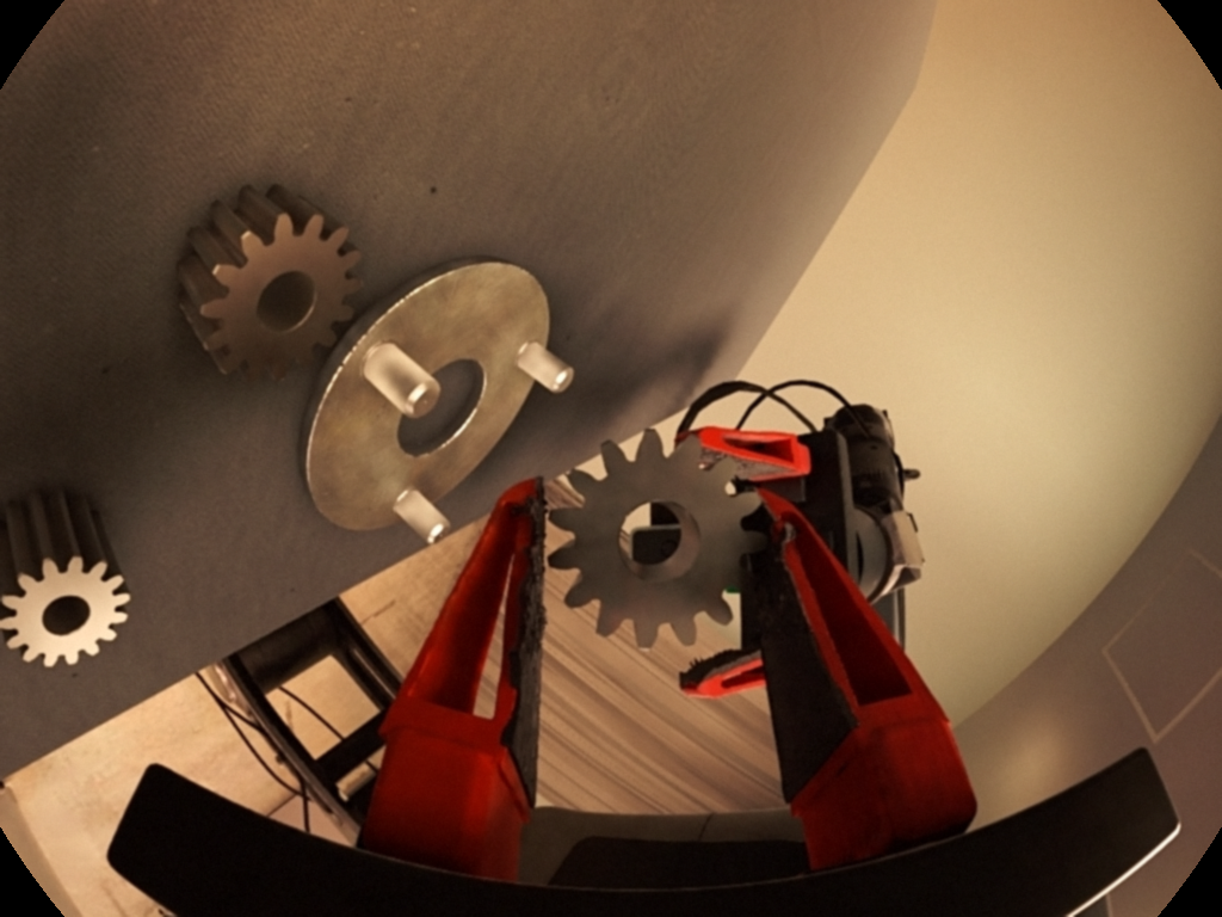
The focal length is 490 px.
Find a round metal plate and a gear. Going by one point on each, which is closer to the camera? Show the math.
Round metal plate: pixel (497, 309), depth ≈ 19.0 cm
Gear: pixel (605, 579), depth ≈ 8.9 cm
Depths: 8.9 < 19.0
Closer to the camera: gear
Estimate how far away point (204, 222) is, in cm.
7.6
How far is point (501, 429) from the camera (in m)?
0.266
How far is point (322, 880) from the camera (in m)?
0.022
